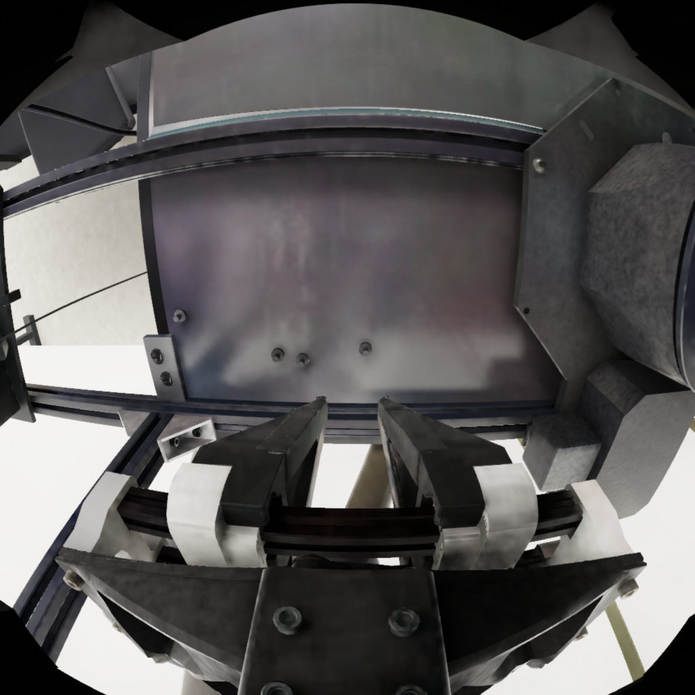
[request] What's the distance from my viewpoint to point (368,390)?
[reply] 227 mm
[request] What is the direct line distance between point (51,392) and point (446,524)?
[reply] 328 mm
[request] Less than 80 mm between the lens and point (566,368)?
[reply] no
[request] whats closer to the camera point (446,524) or point (341,174)
[reply] point (446,524)
[request] What's the distance from my viewpoint to point (51,392)?
[reply] 233 mm
[request] Estimate the distance that separates point (155,182) and point (341,174).
[reply] 113 mm
